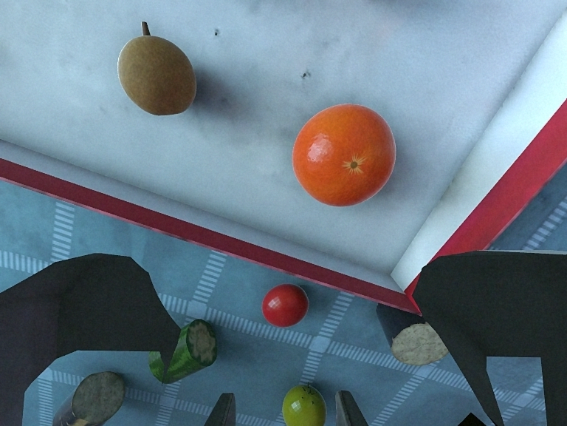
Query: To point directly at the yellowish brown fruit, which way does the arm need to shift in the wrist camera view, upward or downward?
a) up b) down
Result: a)
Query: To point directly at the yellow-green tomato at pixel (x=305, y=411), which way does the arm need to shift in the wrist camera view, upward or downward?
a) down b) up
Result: a)
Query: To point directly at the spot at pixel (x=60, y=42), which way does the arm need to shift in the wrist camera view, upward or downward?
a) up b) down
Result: a)
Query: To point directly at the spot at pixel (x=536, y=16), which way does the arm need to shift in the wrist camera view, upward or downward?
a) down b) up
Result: b)
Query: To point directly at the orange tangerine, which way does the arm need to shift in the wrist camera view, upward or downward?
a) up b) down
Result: a)
